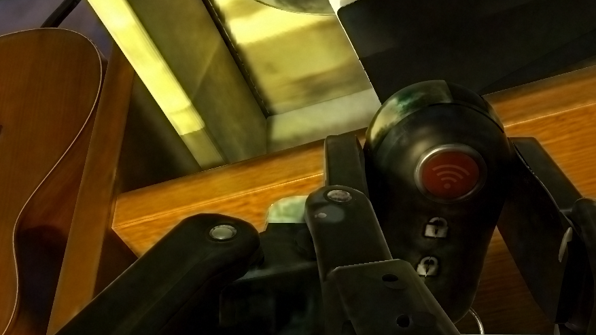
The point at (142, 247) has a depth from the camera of 28.0 centimetres.
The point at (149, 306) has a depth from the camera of 10.0 centimetres.
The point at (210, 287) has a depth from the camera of 11.1 centimetres.
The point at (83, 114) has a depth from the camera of 72.7 centimetres.
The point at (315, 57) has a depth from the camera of 37.2 centimetres.
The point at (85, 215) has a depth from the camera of 27.9 centimetres.
